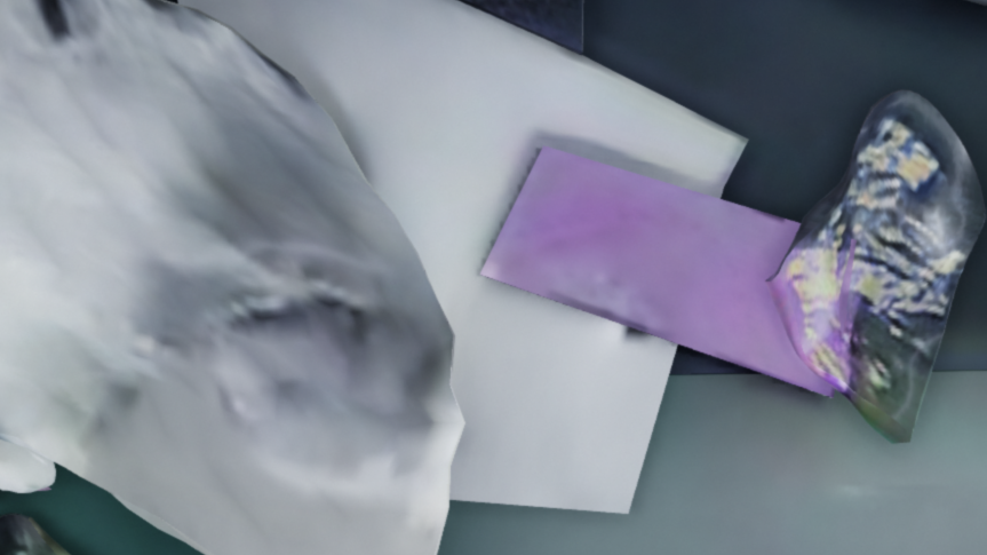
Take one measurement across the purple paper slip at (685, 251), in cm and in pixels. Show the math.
True size ≈ 5.6 cm
Edges: (656, 336), (706, 194)
Size in the image = √((706 - 656)² + (336 - 194)²) = 151 px
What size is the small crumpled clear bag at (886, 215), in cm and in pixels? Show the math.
True size ≈ 11.5 cm
Edges: (829, 385), (926, 99)
Size in the image = √((926 - 829)² + (385 - 99)²) = 302 px
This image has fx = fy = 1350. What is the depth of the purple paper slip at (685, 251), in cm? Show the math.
Depth = focal length · true size / size in the image = 1350 · 5.6 / 151 = 50.1 cm
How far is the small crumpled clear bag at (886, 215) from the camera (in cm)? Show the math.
Depth = focal length · true size / size in the image = 1350 · 11.5 / 302 = 51.4 cm
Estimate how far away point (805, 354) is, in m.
0.497
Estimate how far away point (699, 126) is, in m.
0.506
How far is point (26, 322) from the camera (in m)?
0.424
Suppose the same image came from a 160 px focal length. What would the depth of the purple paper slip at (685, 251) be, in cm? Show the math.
Depth = focal length · true size / size in the image = 160 · 5.6 / 151 = 5.9 cm
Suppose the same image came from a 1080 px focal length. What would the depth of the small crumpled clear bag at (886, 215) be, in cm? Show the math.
Depth = focal length · true size / size in the image = 1080 · 11.5 / 302 = 41.1 cm
